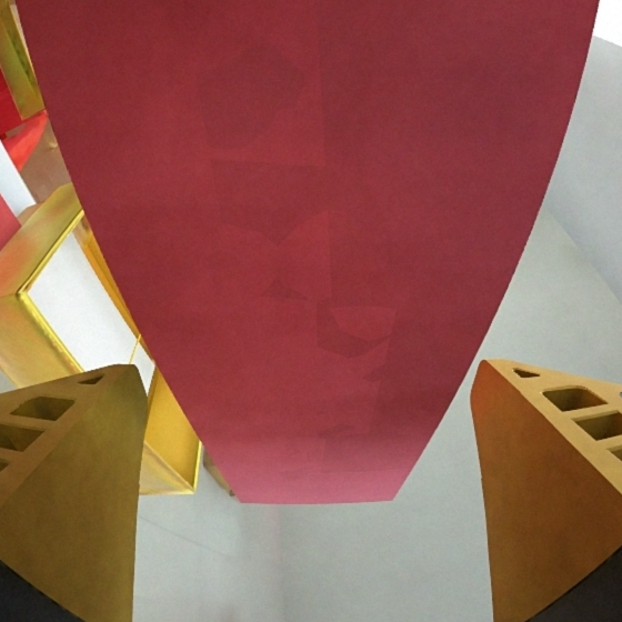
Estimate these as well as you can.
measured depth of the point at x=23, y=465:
0.050 m
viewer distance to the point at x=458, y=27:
0.030 m
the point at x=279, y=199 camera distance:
0.044 m
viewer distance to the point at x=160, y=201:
0.044 m
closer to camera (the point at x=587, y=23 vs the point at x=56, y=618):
the point at x=587, y=23
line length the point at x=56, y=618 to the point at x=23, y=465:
0.027 m
